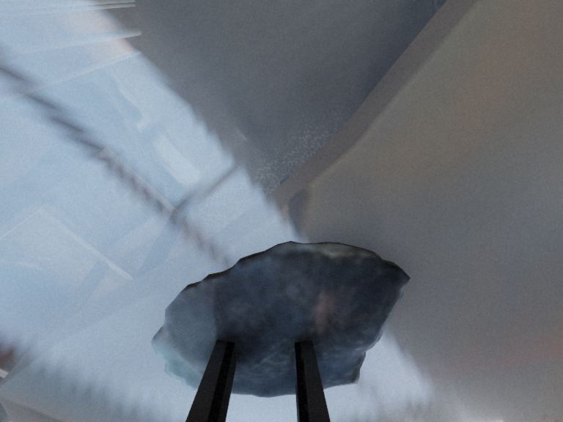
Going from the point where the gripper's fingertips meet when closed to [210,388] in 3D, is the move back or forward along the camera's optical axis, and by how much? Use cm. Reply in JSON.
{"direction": "back", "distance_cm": 2.6}

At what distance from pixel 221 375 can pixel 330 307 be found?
45 mm

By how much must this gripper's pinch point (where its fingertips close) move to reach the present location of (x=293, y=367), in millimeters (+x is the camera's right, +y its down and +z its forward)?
(12, 11, 4)

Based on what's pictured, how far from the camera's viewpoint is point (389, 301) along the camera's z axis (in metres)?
0.105

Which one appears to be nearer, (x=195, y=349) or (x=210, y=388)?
(x=210, y=388)

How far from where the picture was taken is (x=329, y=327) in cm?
10.8

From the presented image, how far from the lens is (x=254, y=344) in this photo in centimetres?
11.1

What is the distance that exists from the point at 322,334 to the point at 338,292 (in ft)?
0.066

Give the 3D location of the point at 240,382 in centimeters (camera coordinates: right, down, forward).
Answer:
(-1.9, 8.0, 12.9)

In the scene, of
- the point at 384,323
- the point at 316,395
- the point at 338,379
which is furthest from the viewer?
the point at 338,379

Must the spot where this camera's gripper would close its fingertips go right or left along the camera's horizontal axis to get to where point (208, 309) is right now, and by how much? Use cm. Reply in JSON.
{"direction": "left", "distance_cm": 2.2}

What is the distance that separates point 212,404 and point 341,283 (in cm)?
5.7

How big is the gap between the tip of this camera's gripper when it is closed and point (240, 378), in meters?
0.023

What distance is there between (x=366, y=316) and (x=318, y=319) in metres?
0.019

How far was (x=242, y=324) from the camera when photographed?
108 mm

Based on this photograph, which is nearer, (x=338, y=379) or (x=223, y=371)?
(x=223, y=371)

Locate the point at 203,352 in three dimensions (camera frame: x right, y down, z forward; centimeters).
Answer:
(-3.2, 5.9, 11.5)

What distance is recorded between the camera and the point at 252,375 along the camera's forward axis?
12.2cm

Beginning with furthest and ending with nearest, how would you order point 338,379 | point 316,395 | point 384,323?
point 338,379 → point 384,323 → point 316,395

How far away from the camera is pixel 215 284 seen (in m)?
0.102

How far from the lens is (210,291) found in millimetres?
104

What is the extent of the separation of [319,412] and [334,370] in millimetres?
47

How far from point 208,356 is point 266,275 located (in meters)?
0.048

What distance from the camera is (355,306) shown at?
0.346 feet

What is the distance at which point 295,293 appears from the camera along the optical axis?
101 mm

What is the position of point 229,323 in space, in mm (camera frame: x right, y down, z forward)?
(-20, 44, 109)

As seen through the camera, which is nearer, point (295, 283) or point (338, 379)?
point (295, 283)
